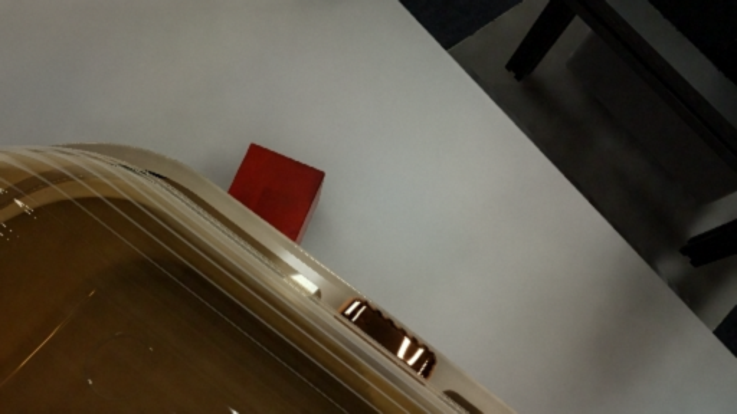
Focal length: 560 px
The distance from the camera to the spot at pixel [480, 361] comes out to 0.370 metres.
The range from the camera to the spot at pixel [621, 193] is 0.752 metres.
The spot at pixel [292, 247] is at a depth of 0.235 metres.
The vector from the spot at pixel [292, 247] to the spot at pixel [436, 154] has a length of 0.209 metres.
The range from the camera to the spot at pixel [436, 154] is 0.418 metres.
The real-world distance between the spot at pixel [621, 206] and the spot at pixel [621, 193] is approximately 0.019 metres.
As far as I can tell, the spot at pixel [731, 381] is 0.394 metres from the camera.
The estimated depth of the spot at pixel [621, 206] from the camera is 0.745 metres.
